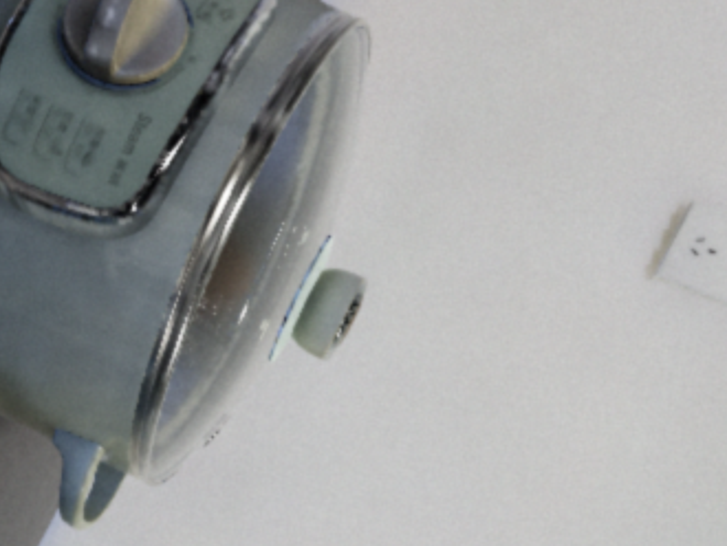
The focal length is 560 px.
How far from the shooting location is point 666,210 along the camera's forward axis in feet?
2.396

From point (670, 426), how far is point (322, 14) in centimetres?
58.4

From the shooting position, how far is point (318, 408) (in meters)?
0.602

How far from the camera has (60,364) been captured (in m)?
0.181

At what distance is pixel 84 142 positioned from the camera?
16.6cm

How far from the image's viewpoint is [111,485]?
0.829 ft

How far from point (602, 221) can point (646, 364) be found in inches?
6.13

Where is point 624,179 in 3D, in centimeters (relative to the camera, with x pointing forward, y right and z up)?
(73.5, 24.1, 7.7)

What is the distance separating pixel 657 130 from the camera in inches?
29.79

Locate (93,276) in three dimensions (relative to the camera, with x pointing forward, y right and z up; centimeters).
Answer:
(17.3, -9.2, -0.1)

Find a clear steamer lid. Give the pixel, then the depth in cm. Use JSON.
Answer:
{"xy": [296, 194], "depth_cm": 21.4}

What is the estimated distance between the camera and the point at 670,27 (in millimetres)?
796

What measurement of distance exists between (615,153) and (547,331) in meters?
0.205

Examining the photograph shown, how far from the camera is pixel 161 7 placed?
0.181 meters
